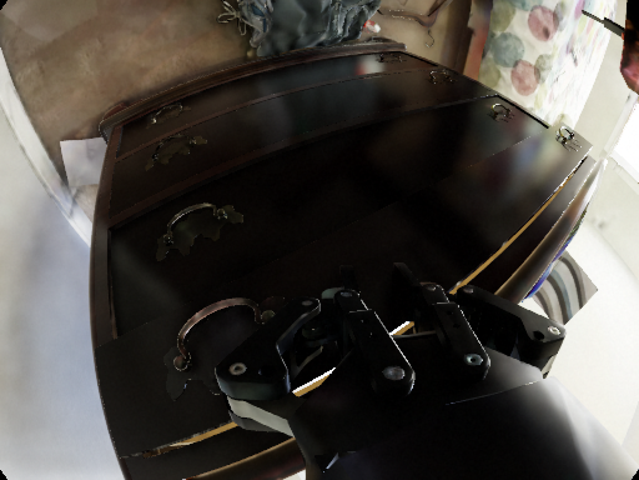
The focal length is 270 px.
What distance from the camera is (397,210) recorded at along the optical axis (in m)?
0.21

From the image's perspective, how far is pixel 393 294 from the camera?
165 mm

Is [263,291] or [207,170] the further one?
[207,170]

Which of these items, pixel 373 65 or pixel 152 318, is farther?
pixel 373 65

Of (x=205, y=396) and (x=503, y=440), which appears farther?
(x=205, y=396)

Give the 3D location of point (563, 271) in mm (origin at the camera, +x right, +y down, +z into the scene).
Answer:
(448, 58, 353)

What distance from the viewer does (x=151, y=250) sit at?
0.796ft

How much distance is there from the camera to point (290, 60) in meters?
0.57

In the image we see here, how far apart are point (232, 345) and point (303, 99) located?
16.01 inches

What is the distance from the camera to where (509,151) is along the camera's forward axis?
0.27 meters

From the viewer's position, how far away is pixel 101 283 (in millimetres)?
212

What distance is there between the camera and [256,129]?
36.1 centimetres

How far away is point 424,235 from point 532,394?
0.17m

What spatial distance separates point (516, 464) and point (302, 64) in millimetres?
724

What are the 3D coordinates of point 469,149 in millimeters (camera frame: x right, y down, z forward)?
(215, -130, 332)

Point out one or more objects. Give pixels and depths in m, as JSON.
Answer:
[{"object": "dresser drawer", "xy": [232, 129], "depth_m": 0.367}]

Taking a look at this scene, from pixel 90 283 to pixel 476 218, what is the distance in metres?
0.38

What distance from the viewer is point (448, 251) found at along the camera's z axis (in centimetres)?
18.7
